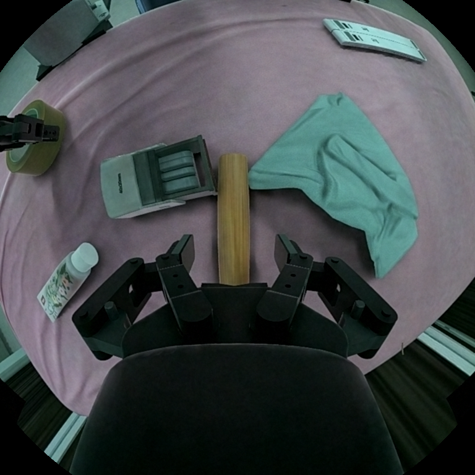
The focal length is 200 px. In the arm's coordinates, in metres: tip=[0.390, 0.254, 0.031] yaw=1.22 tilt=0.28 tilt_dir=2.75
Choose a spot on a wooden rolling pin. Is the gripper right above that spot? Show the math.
Wooden rolling pin: pixel (232, 201)
Spot straight below the gripper: (234, 243)
Offset right in the image ≈ -0.001 m
Offset up in the image ≈ 0.036 m
Image right, in the arm's axes = (cos(yaw), sin(yaw)) = (cos(1.22), sin(1.22)) = (0.344, 0.939)
Image up, in the arm's axes = (-sin(yaw), cos(yaw)) = (-0.939, 0.344)
Move = offset right * image right + offset up * image up = -0.001 * (0.344, 0.939) + 0.036 * (-0.939, 0.344) = (-0.034, 0.011) m
New position = tip + move = (0.390, 0.254) + (-0.034, 0.011) = (0.356, 0.265) m
Distance to move = sqrt((-0.034)^2 + 0.011^2) = 0.036 m
Lined up (within 0.02 m)? 0.036 >= 0.02, so no
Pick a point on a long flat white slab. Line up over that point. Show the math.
Long flat white slab: pixel (344, 40)
Spot straight below the gripper: (234, 243)
Offset right in the image ≈ 0.164 m
Offset up in the image ≈ 0.295 m
Image right, in the arm's axes = (cos(yaw), sin(yaw)) = (cos(1.22), sin(1.22)) = (0.344, 0.939)
Image up, in the arm's axes = (-sin(yaw), cos(yaw)) = (-0.939, 0.344)
Move = offset right * image right + offset up * image up = 0.164 * (0.344, 0.939) + 0.295 * (-0.939, 0.344) = (-0.221, 0.255) m
New position = tip + move = (0.390, 0.254) + (-0.221, 0.255) = (0.169, 0.509) m
Distance to move = sqrt((-0.221)^2 + 0.255^2) = 0.337 m
Lined up before the move (within 0.02 m)? 0.337 >= 0.02, so no
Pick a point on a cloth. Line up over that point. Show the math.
Cloth: pixel (330, 158)
Spot straight below the gripper: (234, 243)
Offset right in the image ≈ 0.100 m
Offset up in the image ≈ 0.085 m
Image right, in the arm's axes = (cos(yaw), sin(yaw)) = (cos(1.22), sin(1.22)) = (0.344, 0.939)
Image up, in the arm's axes = (-sin(yaw), cos(yaw)) = (-0.939, 0.344)
Move = offset right * image right + offset up * image up = 0.100 * (0.344, 0.939) + 0.085 * (-0.939, 0.344) = (-0.045, 0.123) m
New position = tip + move = (0.390, 0.254) + (-0.045, 0.123) = (0.345, 0.377) m
Distance to move = sqrt((-0.045)^2 + 0.123^2) = 0.131 m
Lined up before the move (within 0.02 m)? 0.131 >= 0.02, so no
